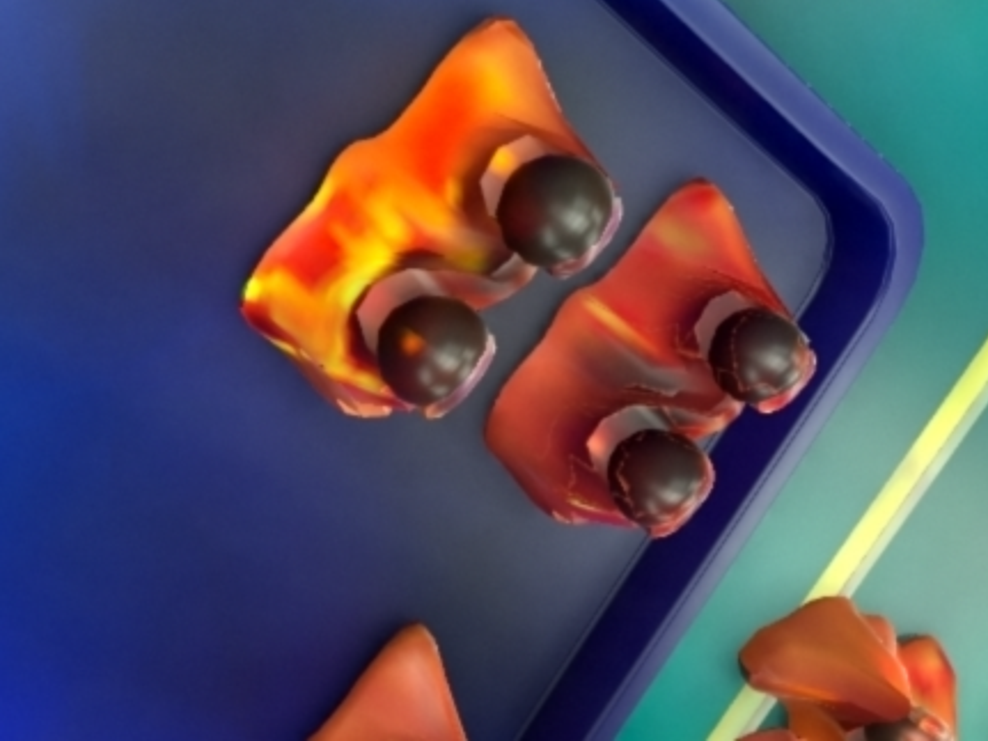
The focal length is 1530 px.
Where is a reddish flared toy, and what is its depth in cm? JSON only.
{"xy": [684, 359], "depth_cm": 30.9}
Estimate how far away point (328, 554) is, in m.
0.32
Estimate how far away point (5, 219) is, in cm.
25.6
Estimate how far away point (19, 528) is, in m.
0.28
